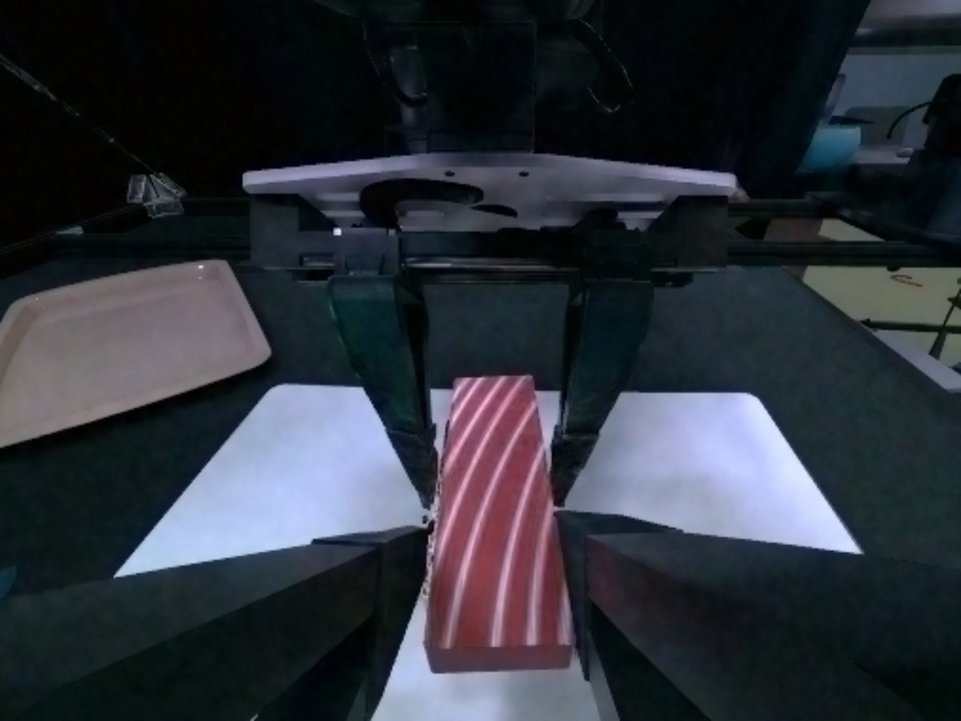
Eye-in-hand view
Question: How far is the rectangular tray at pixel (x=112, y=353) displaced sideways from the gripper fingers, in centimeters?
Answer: 26.2 cm to the left

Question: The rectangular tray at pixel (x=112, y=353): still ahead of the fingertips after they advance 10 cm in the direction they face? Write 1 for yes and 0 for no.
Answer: 1

